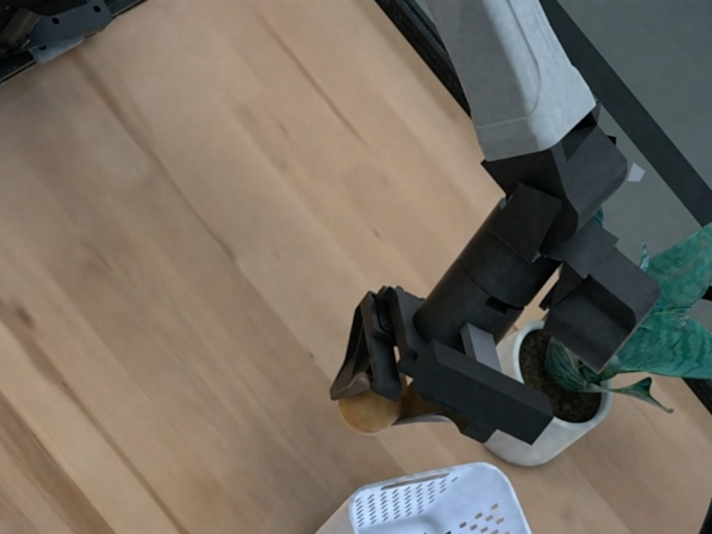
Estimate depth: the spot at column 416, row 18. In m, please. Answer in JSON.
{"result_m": 1.85}

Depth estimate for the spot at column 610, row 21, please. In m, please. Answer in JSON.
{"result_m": 3.33}

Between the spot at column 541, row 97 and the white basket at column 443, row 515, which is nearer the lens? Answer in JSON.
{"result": "spot at column 541, row 97"}

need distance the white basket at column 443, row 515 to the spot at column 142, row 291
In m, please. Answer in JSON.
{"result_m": 0.28}

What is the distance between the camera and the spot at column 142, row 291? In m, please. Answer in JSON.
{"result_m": 1.60}

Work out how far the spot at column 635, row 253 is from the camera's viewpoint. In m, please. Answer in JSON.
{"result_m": 3.13}

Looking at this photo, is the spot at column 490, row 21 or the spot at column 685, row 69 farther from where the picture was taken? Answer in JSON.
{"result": "spot at column 685, row 69"}

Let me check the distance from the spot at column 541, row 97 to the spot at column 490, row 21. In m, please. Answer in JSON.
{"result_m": 0.06}

